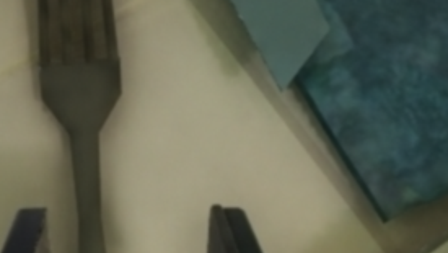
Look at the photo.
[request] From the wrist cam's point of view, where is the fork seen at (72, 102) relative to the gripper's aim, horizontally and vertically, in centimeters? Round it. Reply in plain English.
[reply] Just 2 centimetres left and 2 centimetres up.
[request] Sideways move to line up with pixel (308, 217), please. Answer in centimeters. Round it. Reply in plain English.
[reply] 5 centimetres right, approximately.
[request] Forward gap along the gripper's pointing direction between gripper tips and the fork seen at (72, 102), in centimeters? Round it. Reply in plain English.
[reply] 5 centimetres more.
